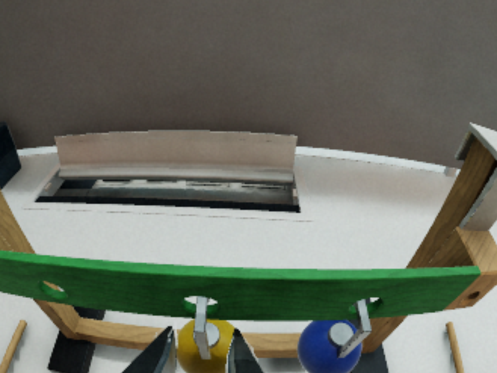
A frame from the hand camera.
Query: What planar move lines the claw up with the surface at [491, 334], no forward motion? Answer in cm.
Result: 28.9 centimetres right, then 10.9 centimetres down
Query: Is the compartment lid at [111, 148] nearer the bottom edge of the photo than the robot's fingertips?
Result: no
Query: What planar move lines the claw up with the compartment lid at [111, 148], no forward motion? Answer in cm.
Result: 16.9 centimetres left, then 3.3 centimetres up
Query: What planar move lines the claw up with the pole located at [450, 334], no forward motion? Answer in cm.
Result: 21.6 centimetres right, then 9.4 centimetres down
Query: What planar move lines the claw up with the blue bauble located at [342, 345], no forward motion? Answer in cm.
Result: 6.1 centimetres right, then 1.5 centimetres down
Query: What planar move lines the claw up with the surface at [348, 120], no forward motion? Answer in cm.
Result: 18.1 centimetres right, then 7.4 centimetres up
